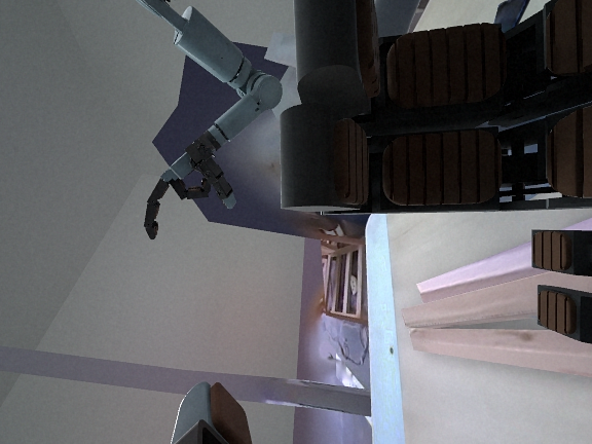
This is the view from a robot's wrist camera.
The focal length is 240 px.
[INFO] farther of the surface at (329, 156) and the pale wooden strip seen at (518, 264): the pale wooden strip seen at (518, 264)
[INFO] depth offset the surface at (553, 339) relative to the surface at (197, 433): 10.1 cm
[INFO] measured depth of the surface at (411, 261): 32.7 cm
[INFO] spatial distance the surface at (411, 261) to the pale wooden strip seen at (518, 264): 14.2 cm
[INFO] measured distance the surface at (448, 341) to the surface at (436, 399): 6.9 cm
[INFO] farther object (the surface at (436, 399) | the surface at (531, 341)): the surface at (436, 399)
